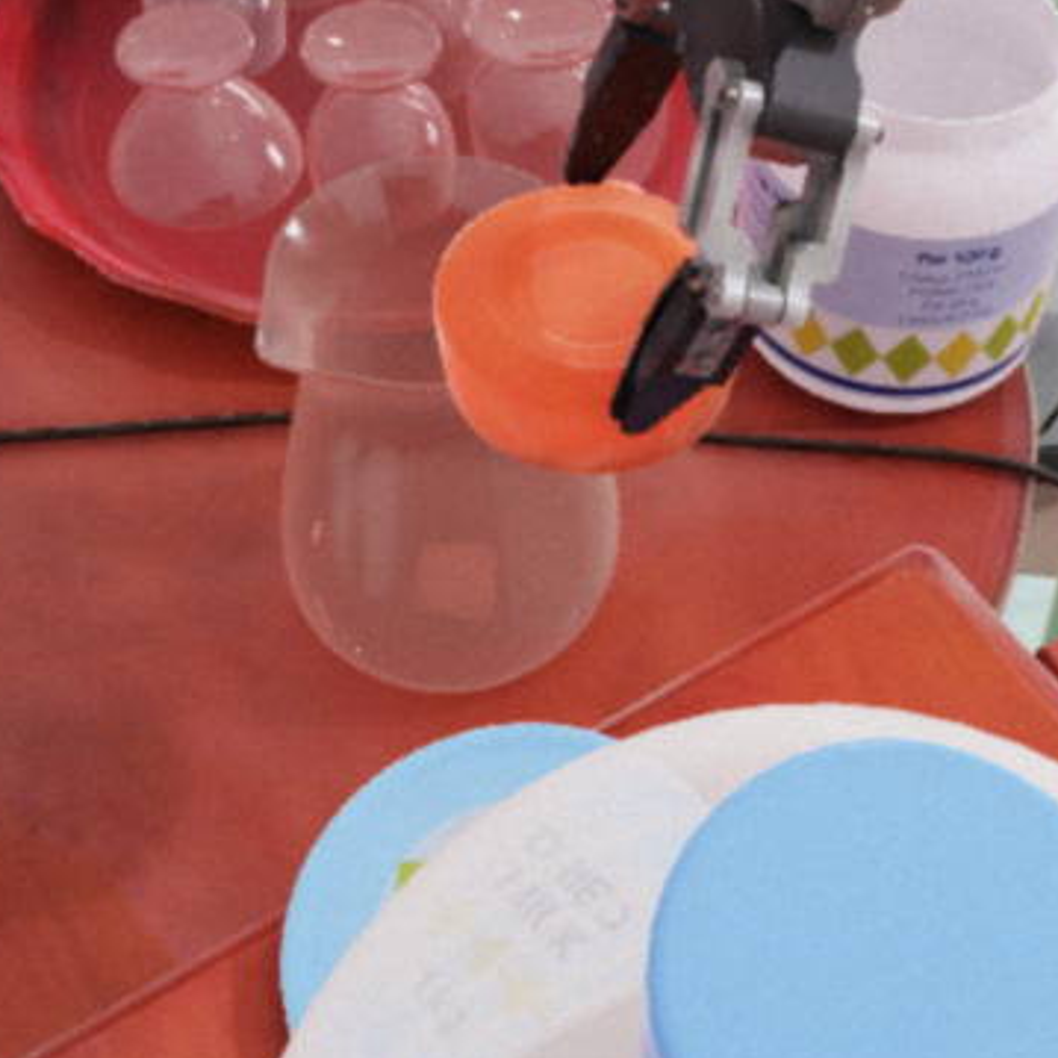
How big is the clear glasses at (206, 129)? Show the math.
True size ≈ 10.1 cm
Opposite edges: (206, 2), (206, 229)
Apparent size = 229 − 2 = 227 px
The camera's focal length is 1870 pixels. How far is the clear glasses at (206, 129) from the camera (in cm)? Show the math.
Depth = focal length × true size / apparent size = 1870 × 10.1 / 227 = 83.2 cm
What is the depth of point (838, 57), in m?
0.433
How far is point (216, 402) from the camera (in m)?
0.784
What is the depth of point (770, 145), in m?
0.437
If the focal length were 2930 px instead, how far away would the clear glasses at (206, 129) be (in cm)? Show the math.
Depth = focal length × true size / apparent size = 2930 × 10.1 / 227 = 130.4 cm
